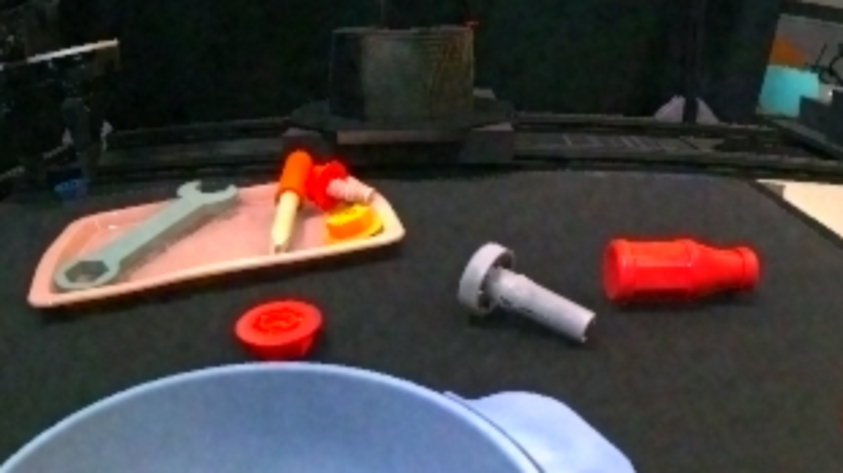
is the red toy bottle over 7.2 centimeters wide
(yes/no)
No.
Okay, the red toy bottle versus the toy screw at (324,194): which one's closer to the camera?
red toy bottle
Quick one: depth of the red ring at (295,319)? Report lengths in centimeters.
23.8
